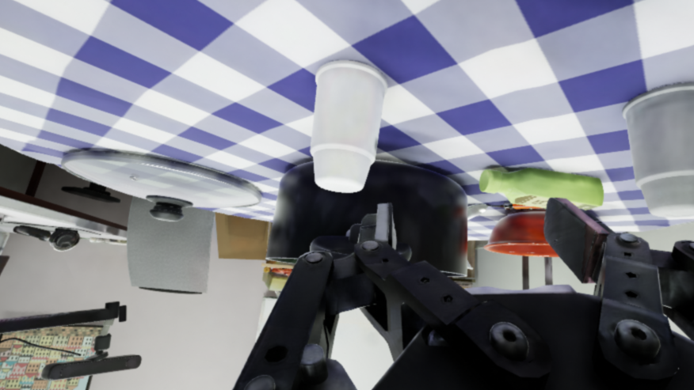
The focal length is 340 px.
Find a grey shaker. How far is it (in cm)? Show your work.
Position in the image: (677, 187)
Edges: (668, 85), (677, 217)
Apparent size = sqrt((677 - 668)^2 + (217 - 85)^2) = 132 px
True size: about 7.5 cm
Distance = focal length * true size / apparent size = 340 * 7.5 / 132 = 19.3 cm
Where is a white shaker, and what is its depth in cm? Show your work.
Position in the image: (357, 99)
Edges: (343, 192), (353, 61)
Apparent size = sqrt((353 - 343)^2 + (192 - 61)^2) = 131 px
True size: about 7.6 cm
Distance = focal length * true size / apparent size = 340 * 7.6 / 131 = 19.7 cm
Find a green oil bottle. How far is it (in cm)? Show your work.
Position in the image: (492, 181)
Edges: (479, 179), (603, 197)
Apparent size = sqrt((603 - 479)^2 + (197 - 179)^2) = 125 px
True size: about 12.4 cm
Distance = focal length * true size / apparent size = 340 * 12.4 / 125 = 33.7 cm
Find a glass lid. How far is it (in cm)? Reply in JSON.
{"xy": [157, 188], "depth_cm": 44.9}
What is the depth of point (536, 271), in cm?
181.7
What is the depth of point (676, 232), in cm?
119.9
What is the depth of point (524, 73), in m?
0.195
